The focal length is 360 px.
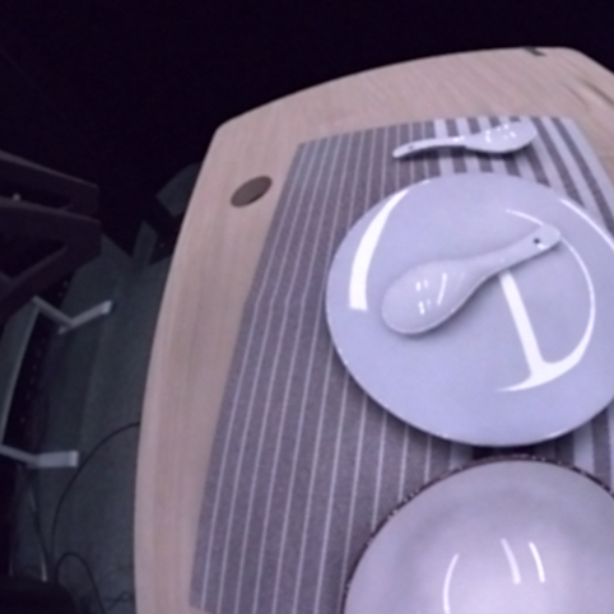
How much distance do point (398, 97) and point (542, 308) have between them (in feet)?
1.117

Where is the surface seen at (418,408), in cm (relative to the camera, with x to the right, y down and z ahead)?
(5.6, 5.0, 17.0)

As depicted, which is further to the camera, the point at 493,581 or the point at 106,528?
the point at 106,528

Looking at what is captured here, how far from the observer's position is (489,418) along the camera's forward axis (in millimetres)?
155

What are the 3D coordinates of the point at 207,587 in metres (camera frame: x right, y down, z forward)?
(-0.067, 0.170, 0.169)

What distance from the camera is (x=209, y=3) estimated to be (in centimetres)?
90.1

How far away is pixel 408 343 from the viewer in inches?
7.84

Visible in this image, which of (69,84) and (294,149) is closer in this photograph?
(294,149)

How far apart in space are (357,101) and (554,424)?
1.426 feet

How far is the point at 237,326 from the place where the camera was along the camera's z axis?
10.81 inches

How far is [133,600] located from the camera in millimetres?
761

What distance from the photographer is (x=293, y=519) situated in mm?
176

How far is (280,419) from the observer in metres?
0.214

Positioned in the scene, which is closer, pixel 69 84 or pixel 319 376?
pixel 319 376

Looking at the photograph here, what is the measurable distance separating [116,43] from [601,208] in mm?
1494

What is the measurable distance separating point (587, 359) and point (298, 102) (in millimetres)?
496

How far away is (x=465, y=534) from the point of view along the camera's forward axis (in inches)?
5.10
